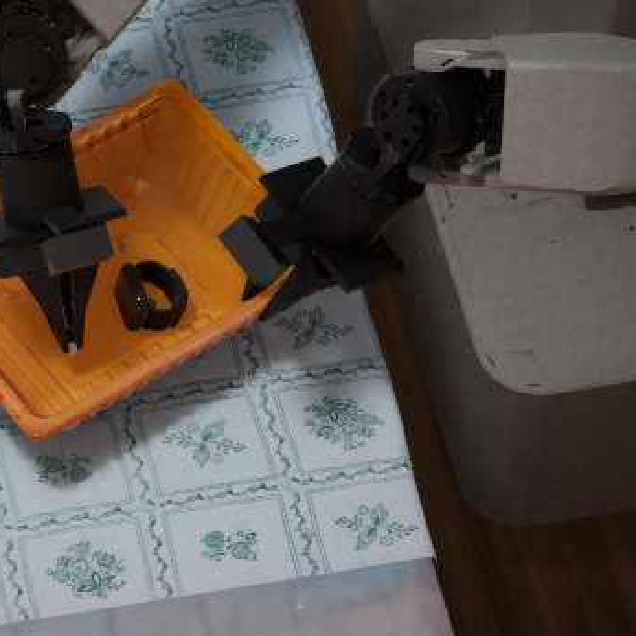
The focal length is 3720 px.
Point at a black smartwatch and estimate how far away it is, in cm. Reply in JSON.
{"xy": [146, 315], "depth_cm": 263.8}
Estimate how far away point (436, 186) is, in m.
3.02
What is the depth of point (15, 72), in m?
2.51
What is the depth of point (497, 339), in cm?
293.0
